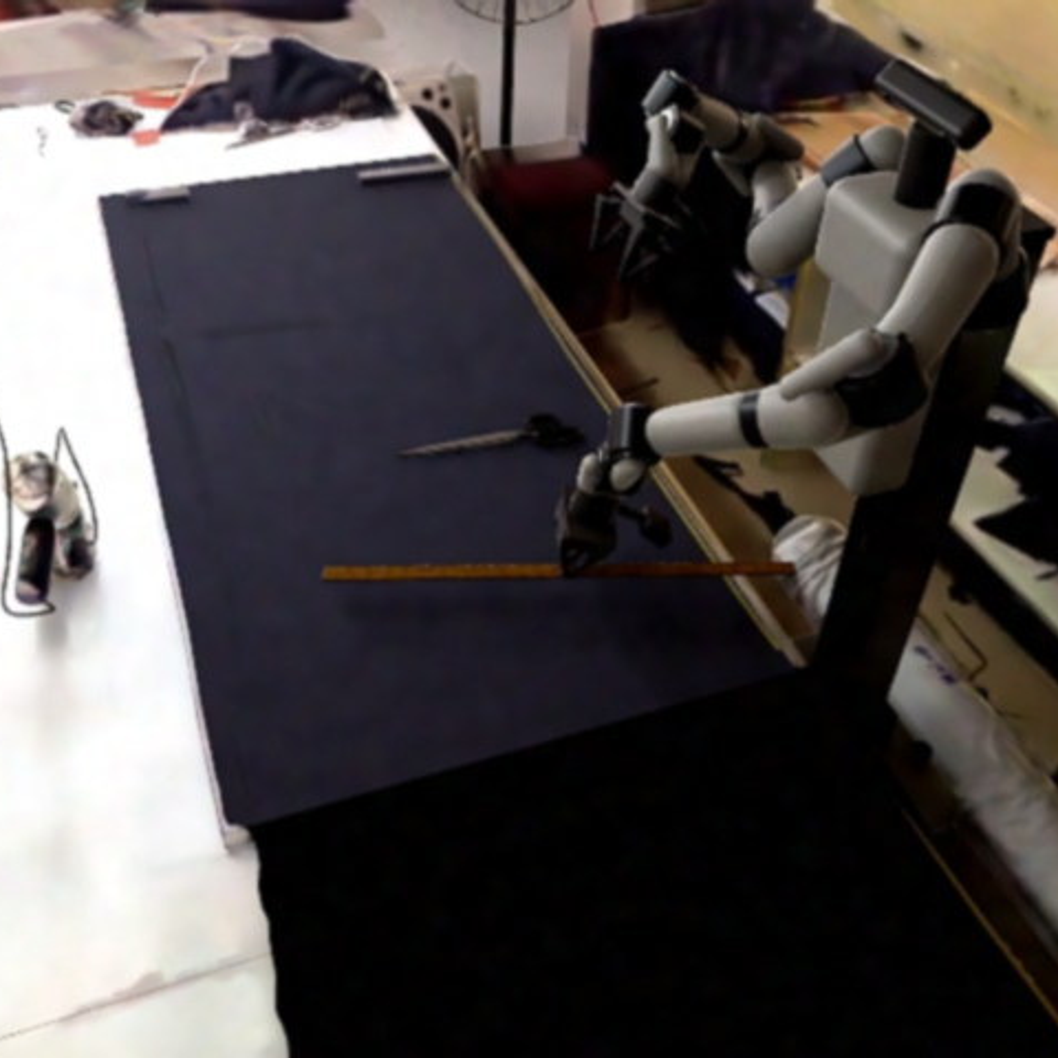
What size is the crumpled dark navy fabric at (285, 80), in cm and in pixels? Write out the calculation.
Physical size: about 46.4 cm
Edge pixels: (185, 89), (380, 73)
Size in the image = sqrt((380 - 185)^2 + (89 - 73)^2) = 196 px
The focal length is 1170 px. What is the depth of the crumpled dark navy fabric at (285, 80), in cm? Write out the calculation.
Depth = focal length * physical size / size in the image = 1170 * 46.4 / 196 = 277.0 cm
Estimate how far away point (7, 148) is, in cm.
261.0
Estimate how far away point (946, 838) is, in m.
2.112
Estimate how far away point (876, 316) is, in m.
1.437
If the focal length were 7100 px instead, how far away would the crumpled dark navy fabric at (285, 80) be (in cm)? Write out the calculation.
Depth = focal length * physical size / size in the image = 7100 * 46.4 / 196 = 1680.8 cm
